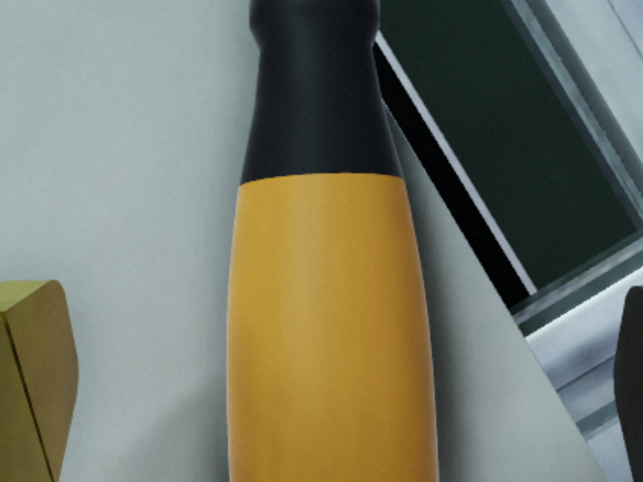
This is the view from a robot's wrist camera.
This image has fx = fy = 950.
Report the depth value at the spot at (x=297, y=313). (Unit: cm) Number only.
10.6
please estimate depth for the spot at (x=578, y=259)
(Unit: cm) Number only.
88.5
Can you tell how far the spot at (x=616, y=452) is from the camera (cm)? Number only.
15.0
